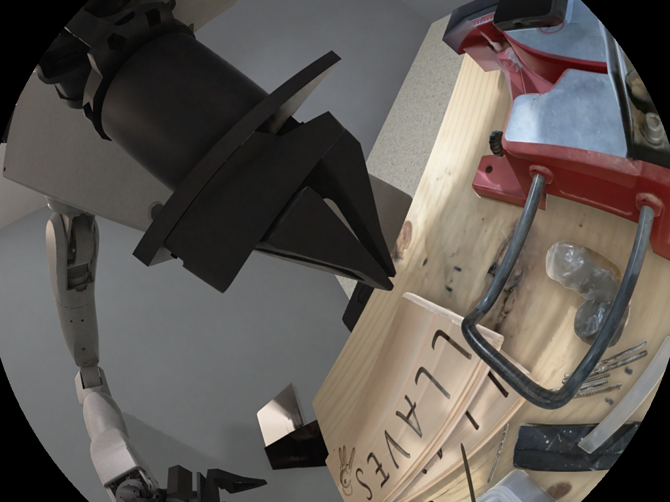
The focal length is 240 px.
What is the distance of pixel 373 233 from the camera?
0.336 ft

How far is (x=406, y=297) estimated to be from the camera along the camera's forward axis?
0.26m

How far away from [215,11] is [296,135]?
0.14 metres

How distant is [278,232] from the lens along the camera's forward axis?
66 millimetres

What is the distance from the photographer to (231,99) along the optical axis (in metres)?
0.06

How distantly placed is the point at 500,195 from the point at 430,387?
193 millimetres

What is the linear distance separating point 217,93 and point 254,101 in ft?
0.04

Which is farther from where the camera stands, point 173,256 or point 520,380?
point 520,380

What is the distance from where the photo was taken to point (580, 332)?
3.84 inches

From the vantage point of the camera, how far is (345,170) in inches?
3.21

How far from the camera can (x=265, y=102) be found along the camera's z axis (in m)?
0.06

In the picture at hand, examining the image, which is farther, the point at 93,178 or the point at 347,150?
the point at 93,178

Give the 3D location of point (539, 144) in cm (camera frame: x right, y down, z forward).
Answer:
(12.4, -6.5, 10.0)

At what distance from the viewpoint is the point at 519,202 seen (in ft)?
0.58

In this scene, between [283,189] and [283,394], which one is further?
[283,394]

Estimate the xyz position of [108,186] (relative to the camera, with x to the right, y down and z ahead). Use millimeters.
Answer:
(-289, -82, 205)

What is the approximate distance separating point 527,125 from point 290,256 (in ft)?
0.56
